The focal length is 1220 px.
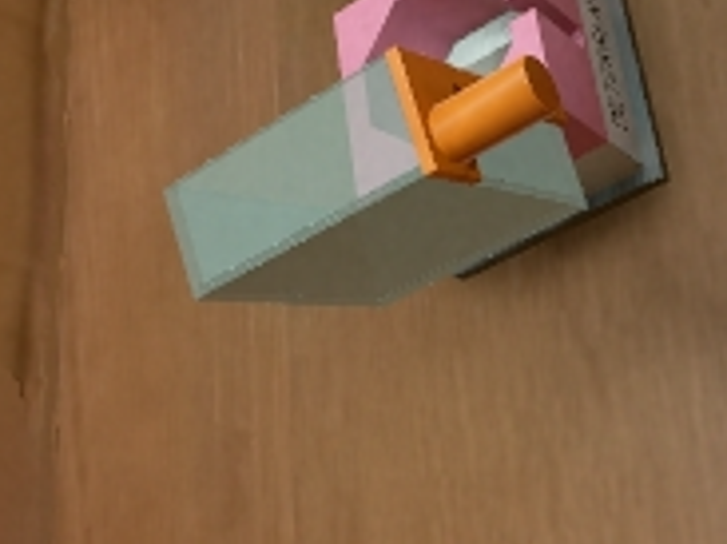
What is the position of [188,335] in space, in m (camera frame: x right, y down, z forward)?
(-0.079, 0.031, 0.589)

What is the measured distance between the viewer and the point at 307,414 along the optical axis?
20.49 inches

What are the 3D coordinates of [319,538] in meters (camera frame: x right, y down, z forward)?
(-0.017, 0.108, 0.496)

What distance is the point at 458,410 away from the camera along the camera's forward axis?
18.33 inches

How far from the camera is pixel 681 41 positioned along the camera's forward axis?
17.50 inches

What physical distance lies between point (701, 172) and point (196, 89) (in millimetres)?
300

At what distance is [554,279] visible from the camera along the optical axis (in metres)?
0.45

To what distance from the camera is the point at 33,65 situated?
71.3cm

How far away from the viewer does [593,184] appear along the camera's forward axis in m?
0.44

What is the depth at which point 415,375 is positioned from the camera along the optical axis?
486mm

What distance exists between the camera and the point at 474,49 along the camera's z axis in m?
0.47

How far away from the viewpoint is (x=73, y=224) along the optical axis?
2.229 ft

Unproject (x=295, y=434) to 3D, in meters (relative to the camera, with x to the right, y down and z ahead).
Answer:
(-0.027, 0.069, 0.522)
